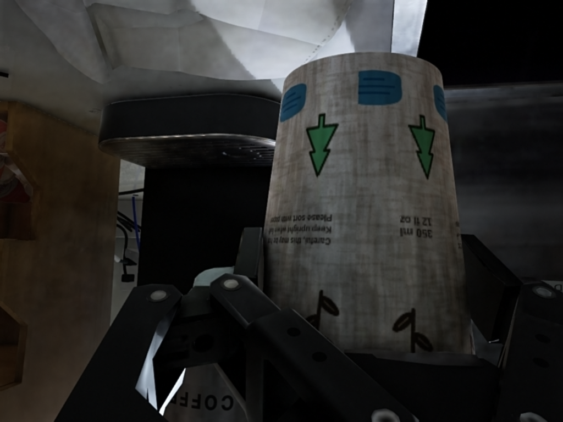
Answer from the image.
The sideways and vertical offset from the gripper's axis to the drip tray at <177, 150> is 123 millimeters left and 23 millimeters down.
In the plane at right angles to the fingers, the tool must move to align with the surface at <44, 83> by 223 millimeters left and 41 millimeters up.
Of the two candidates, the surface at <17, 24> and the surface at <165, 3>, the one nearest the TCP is the surface at <165, 3>.
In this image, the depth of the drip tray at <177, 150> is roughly 408 millimeters.
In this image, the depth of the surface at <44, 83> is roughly 358 millimeters.
